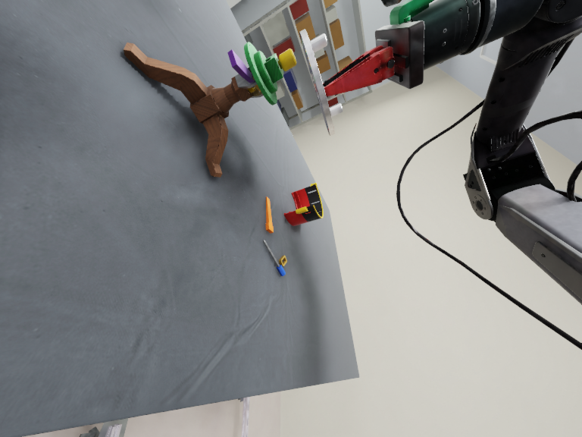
Question: What is the depth value of the surface at <179, 48>? In cm, please.
Answer: 31.1 centimeters

Question: Give an estimate of the distance between the surface at <73, 358> and the carrier disc @ <322, 42>. In cm, please.
Answer: 40.8 centimeters

Question: Estimate depth: the carrier disc @ <322, 42>. In cm, please.
Answer: 27.6 centimeters

Question: the green stepped disc @ <256, 61> further from lens than the brown wooden support @ <213, 160>
Answer: no

Question: Let me know the depth of the surface at <183, 146>. In cm, please.
Answer: 26.1 centimeters

Question: Depth of the pedestal @ <199, 101> from the viewer? In cm, please.
Answer: 26.3 centimeters

